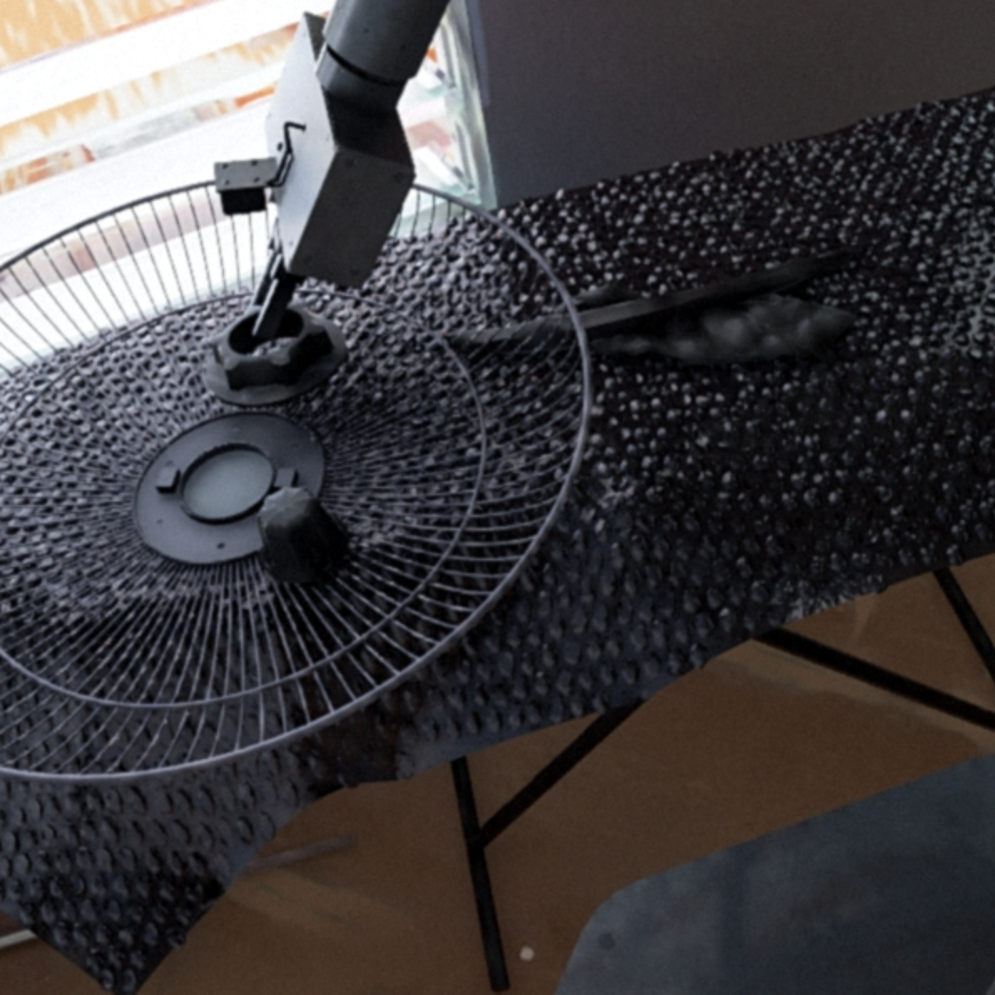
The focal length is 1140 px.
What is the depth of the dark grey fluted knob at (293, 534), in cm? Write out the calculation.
Physical span: about 4.8 cm
Endpoints: (263, 505), (329, 570)
Apparent span = sqrt((329 - 263)^2 + (570 - 505)^2) = 93 px
Depth = focal length * physical span / apparent span = 1140 * 4.8 / 93 = 58.8 cm
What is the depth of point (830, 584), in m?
0.607
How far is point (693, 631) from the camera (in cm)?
61.5
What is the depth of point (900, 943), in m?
0.808
